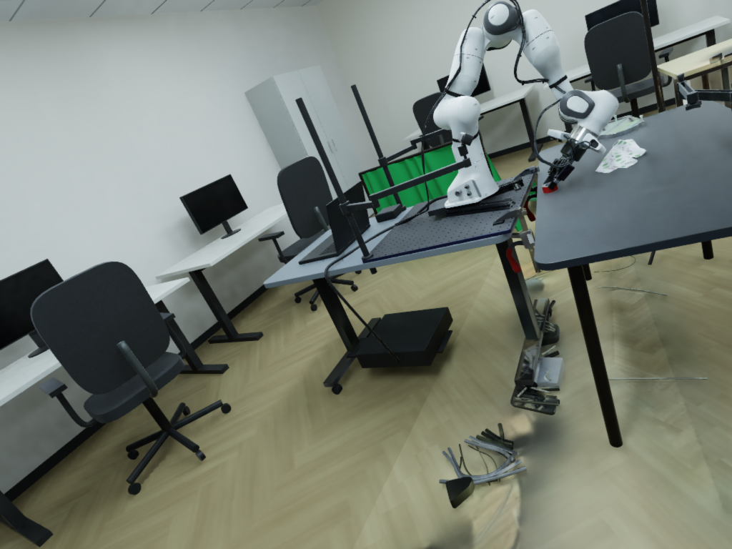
### The spot at pixel (481, 302) from the white crumpled cloth near (613, 158), distance?
116 cm.

### Can you tell how far the spot at pixel (678, 152) is from the camera?
144 cm.

### How far from the spot at pixel (678, 152) is the spot at pixel (247, 432)?
228 cm.

### Judging by depth only, is the spot at pixel (481, 302) nearer to the viewer than the white crumpled cloth near (613, 158)? True or false?
False.

### How far apart, point to point, are the spot at pixel (620, 307) and the spot at pixel (569, 358)?
41 cm.

### Which of the two, the spot at pixel (642, 311) or the spot at pixel (247, 432), is further from the camera?
The spot at pixel (247, 432).

### dist the spot at pixel (642, 311) to the spot at pixel (224, 452)?
214 cm.

